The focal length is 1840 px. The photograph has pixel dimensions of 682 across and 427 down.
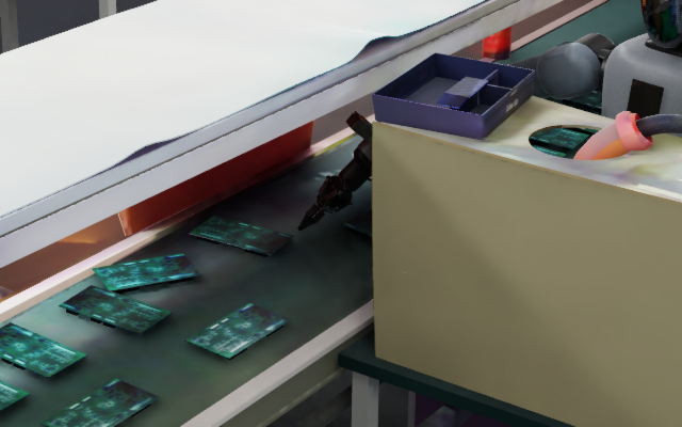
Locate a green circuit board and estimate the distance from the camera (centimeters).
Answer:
(92,298), 339.4 centimeters

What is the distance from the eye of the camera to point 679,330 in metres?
2.897

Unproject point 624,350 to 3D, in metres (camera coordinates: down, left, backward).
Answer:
(0.221, -0.459, -2.971)

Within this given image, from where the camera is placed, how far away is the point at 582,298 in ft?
9.789

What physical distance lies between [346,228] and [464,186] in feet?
2.381

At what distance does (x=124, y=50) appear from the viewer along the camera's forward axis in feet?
10.545

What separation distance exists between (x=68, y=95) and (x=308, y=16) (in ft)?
1.990

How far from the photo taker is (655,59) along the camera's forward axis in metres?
3.455

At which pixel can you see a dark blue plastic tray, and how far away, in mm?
[481, 93], 3183 mm

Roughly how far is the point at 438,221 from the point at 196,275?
23.63 inches

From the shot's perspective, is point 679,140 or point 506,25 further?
point 506,25

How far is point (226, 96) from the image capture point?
9.889 feet

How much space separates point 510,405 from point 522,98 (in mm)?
530

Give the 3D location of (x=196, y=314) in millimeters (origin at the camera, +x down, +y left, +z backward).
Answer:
(185, 266, -3384)

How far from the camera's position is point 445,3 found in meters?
3.529

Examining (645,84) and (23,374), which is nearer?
(23,374)

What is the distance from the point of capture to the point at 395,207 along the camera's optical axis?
314.2 cm

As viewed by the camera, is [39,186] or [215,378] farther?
[215,378]

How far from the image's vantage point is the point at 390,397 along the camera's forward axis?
4862 millimetres
